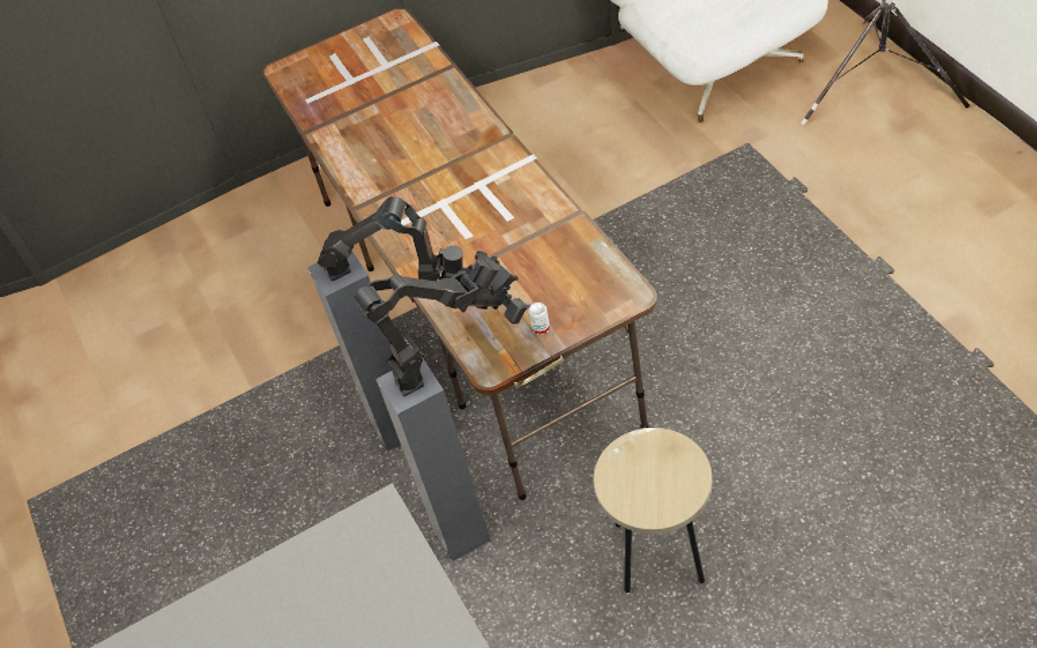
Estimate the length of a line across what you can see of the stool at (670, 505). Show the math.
Physical size ≈ 28.3 cm
Opposite edges: (606, 514), (707, 501)
Size in the image = √((707 − 606)² + (514 − 501)²) = 102 px
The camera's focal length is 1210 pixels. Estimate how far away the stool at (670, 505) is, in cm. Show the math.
Depth = focal length × physical size ÷ size in the image = 1210 × 28.3 ÷ 102 = 335.7 cm
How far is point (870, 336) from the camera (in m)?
4.192
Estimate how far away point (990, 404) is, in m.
3.959
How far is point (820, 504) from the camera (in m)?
3.814
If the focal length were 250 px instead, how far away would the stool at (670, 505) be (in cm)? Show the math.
Depth = focal length × physical size ÷ size in the image = 250 × 28.3 ÷ 102 = 69.4 cm
